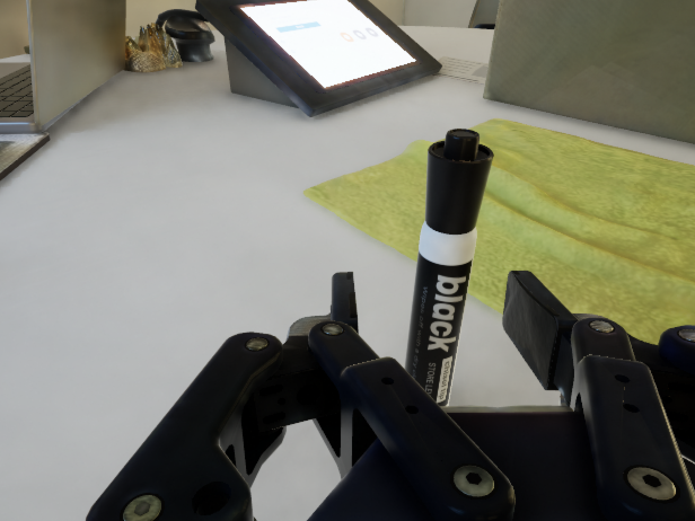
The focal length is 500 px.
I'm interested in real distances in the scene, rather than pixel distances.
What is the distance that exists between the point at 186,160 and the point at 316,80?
0.21 meters

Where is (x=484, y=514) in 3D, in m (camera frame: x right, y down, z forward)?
(0.018, 0.034, 0.067)

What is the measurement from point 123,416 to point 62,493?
35mm

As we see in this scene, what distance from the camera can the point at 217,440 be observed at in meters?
0.09

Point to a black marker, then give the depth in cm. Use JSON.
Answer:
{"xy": [448, 276], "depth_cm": 15.3}

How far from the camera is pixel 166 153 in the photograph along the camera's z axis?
453 mm

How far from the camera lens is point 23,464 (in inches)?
7.17

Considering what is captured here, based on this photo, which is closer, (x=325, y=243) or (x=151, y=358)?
(x=151, y=358)

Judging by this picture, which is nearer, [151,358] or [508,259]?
[151,358]

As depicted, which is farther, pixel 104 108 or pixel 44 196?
pixel 104 108

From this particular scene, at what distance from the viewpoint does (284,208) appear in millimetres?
364

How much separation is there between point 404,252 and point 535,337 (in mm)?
170

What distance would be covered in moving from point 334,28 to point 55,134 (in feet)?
1.23

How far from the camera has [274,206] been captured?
366 mm

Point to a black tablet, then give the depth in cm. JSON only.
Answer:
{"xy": [291, 33], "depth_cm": 61.6}

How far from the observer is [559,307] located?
0.454 feet

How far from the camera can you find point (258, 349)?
0.11m

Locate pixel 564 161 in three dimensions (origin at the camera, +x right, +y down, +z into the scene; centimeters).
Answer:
(19.0, -8.7, 44.3)

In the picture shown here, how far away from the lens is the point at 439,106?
601 mm
